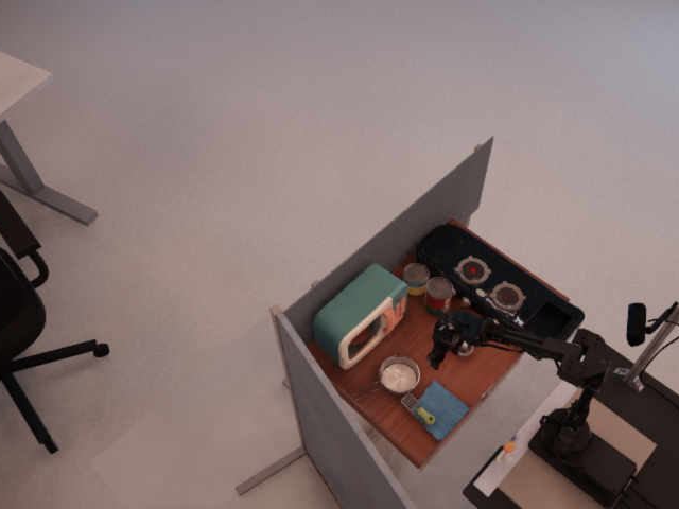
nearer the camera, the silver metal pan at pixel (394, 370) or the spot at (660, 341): The spot at (660, 341)
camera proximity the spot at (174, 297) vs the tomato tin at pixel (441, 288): The tomato tin at pixel (441, 288)
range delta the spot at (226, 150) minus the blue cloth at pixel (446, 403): 1.53 meters
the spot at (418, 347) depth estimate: 1.61 meters
